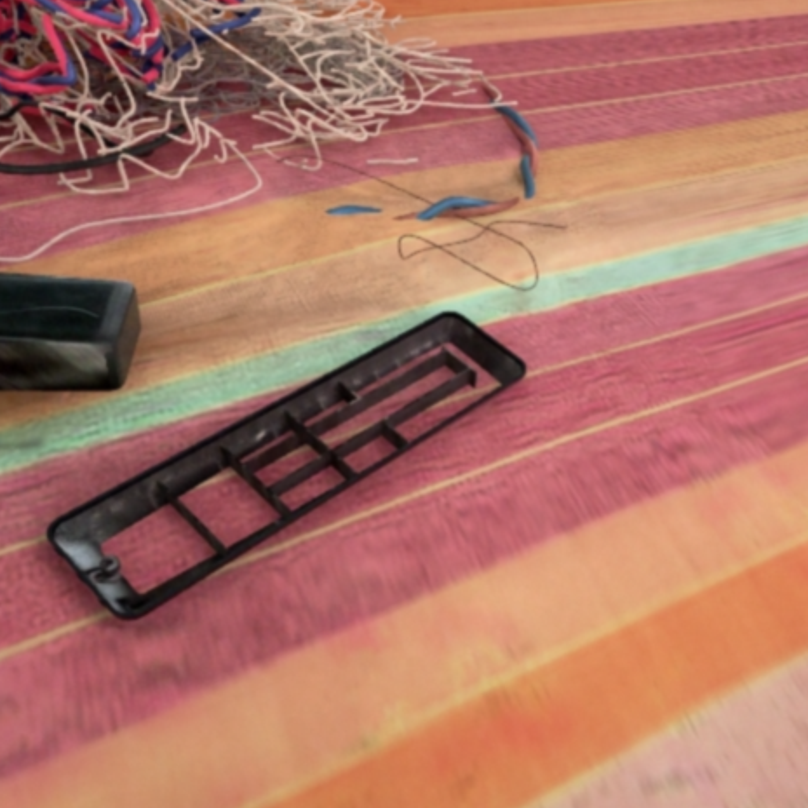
Q: Give me a length estimate for the black remote back casing.
Options: 12 in | 7 in
A: 7 in
